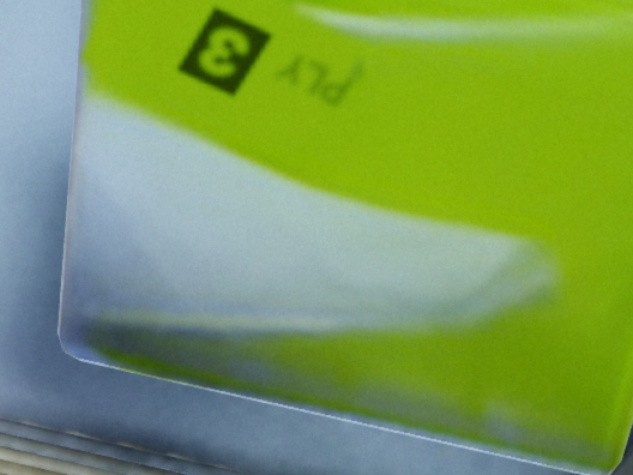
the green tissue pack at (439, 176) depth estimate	20.7 centimetres
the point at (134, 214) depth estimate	21.8 centimetres
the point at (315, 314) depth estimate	21.9 centimetres
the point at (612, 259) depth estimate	20.8 centimetres
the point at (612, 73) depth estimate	19.8 centimetres
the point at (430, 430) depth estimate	22.4 centimetres
